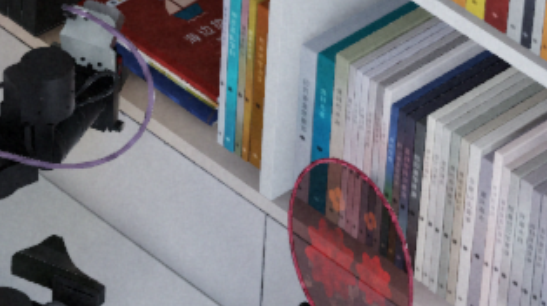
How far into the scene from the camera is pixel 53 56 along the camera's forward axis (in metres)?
4.224

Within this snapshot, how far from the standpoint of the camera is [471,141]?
403.5 centimetres

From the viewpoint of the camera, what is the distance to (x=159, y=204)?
4.446 m

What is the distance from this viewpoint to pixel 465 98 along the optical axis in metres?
4.087

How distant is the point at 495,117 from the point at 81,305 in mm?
460

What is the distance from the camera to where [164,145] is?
438.9 centimetres

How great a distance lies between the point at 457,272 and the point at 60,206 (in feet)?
1.970

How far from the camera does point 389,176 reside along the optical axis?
4.154 metres

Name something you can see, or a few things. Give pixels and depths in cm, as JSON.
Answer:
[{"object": "white cabinet", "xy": [215, 239], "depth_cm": 439.4}, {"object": "fan screen", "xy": [370, 291], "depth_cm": 410.1}, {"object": "blue book", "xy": [175, 91], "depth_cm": 441.0}]

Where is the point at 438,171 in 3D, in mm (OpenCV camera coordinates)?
(165, 18, 4091)

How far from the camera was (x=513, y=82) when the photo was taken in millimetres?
4110

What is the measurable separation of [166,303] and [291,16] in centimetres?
44.5

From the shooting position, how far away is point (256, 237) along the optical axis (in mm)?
4333

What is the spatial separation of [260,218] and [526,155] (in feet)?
1.306

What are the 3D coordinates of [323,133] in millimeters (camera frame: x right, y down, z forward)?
(51, -21, 4208)
